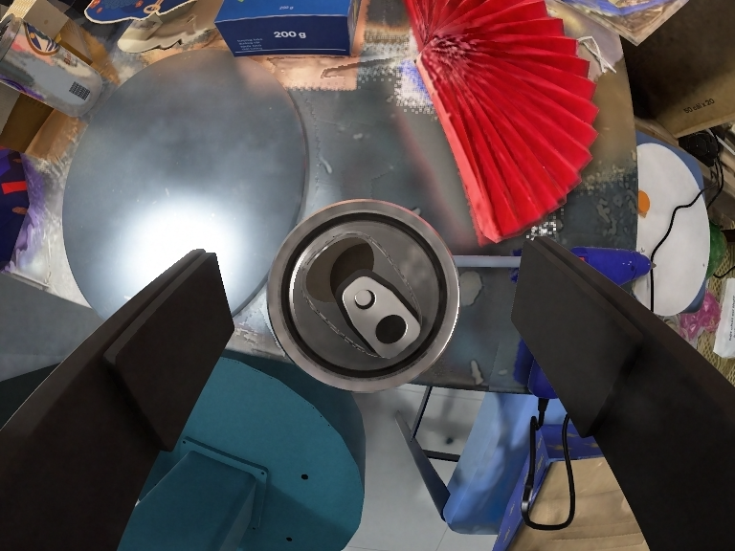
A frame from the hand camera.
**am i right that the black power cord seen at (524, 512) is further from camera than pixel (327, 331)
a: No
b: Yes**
b

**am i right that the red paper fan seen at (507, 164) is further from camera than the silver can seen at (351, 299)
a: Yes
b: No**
a

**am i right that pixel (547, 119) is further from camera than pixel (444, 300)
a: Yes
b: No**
a

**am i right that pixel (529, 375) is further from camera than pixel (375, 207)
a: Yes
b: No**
a

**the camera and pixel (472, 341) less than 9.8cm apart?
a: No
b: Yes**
a

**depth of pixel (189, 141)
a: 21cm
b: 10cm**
a

